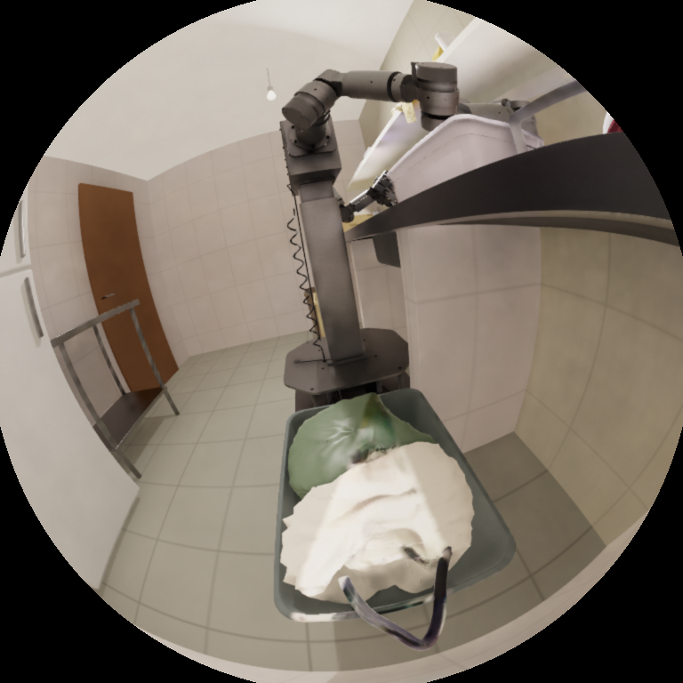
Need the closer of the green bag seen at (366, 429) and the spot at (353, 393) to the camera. green bag seen at (366, 429)
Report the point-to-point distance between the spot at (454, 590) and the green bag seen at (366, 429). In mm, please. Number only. 332
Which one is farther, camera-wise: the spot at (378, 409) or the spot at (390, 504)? spot at (378, 409)
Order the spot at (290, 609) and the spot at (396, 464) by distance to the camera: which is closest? spot at (290, 609)
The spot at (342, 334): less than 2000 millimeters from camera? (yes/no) yes
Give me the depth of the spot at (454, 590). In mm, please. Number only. 160
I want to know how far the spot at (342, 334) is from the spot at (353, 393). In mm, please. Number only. 234
